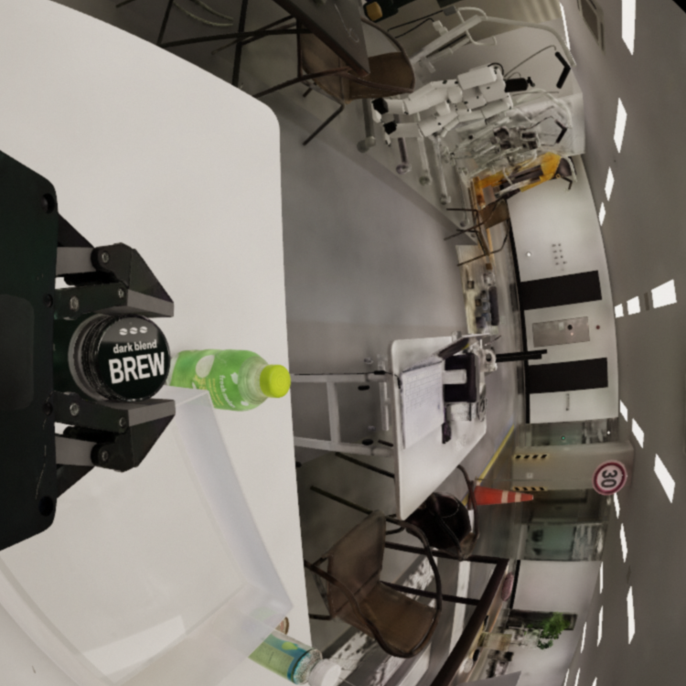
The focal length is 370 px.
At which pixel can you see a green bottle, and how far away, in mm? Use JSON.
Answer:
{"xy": [215, 367], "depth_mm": 338}

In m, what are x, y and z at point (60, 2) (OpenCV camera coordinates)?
(-1.055, -1.247, 0.665)

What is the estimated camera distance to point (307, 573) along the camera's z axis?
1.72 metres

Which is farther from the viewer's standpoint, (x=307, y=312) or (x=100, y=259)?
(x=307, y=312)

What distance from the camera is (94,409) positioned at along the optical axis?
9.7 cm

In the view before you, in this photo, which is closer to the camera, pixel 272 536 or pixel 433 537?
pixel 272 536

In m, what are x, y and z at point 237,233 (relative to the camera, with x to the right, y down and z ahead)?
(-0.148, -0.152, 0.491)

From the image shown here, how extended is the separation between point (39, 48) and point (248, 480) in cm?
61.3

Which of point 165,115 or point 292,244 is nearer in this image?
point 165,115

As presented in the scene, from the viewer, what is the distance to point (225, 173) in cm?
47.2

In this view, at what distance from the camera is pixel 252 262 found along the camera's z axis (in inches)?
20.30

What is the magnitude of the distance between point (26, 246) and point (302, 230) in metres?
1.89

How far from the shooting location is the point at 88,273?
0.370ft

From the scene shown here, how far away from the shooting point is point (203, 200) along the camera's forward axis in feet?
1.45

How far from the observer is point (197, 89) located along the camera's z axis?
16.56 inches

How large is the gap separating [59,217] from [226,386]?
259 millimetres

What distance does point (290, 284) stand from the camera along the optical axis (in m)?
1.76

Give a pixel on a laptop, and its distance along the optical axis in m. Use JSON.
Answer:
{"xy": [415, 420], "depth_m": 1.191}

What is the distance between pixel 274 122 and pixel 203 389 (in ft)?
1.59

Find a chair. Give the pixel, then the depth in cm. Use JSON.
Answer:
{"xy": [393, 631], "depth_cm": 125.5}
